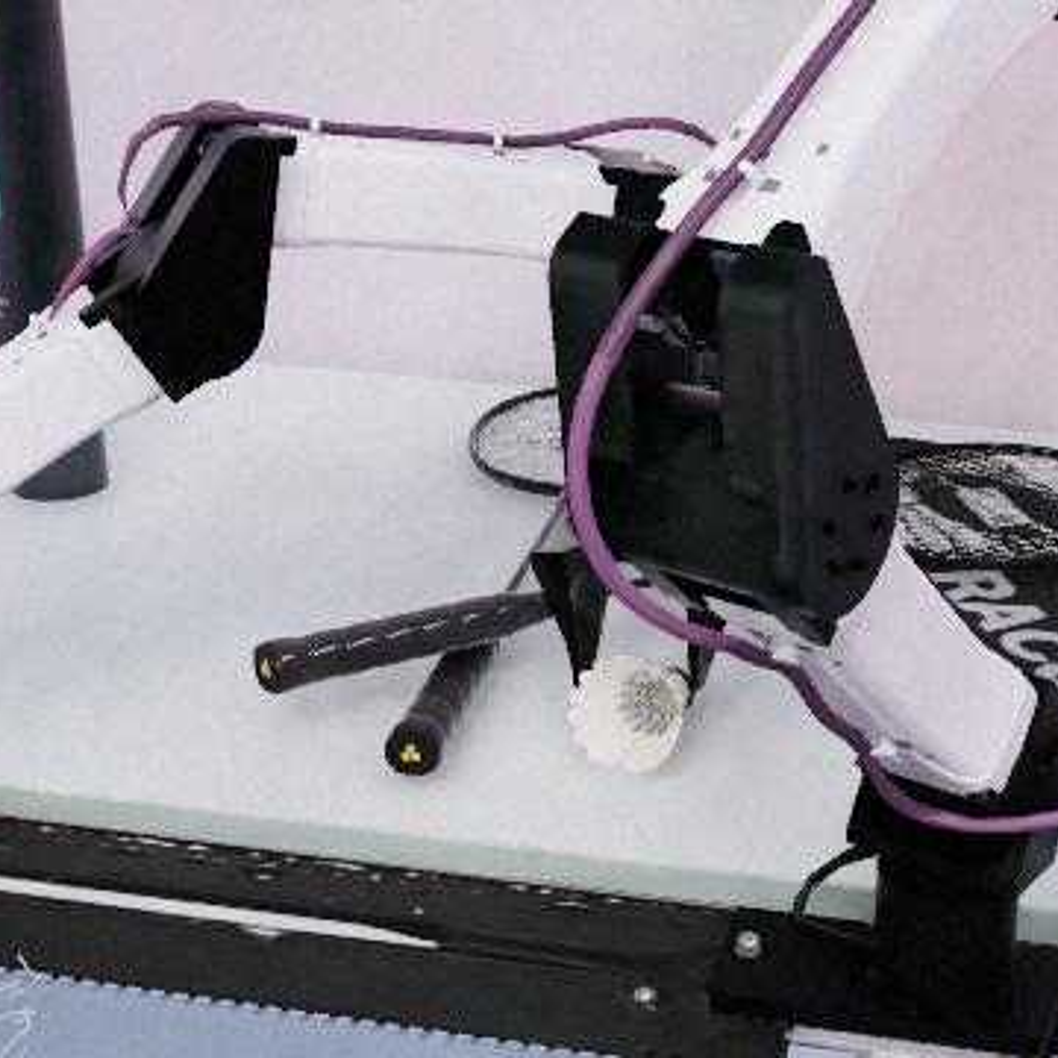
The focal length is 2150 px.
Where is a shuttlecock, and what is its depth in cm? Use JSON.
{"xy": [671, 692], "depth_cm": 120.3}
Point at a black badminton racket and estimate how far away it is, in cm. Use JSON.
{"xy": [459, 630], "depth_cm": 121.0}
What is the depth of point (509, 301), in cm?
174.5
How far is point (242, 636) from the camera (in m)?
1.299
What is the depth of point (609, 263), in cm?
65.9
